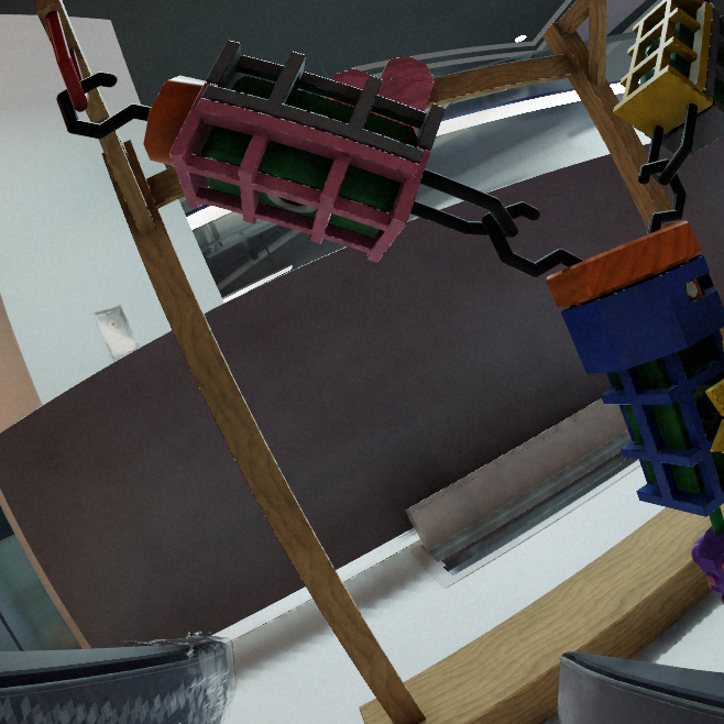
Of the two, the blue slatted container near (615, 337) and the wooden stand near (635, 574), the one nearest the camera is the blue slatted container.
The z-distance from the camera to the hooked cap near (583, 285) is 15.5 centimeters.
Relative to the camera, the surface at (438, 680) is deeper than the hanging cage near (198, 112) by 14.3 centimeters.
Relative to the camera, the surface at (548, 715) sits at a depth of 22.9 centimeters.
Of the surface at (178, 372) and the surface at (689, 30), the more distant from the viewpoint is the surface at (178, 372).
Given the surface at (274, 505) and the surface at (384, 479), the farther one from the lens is the surface at (384, 479).
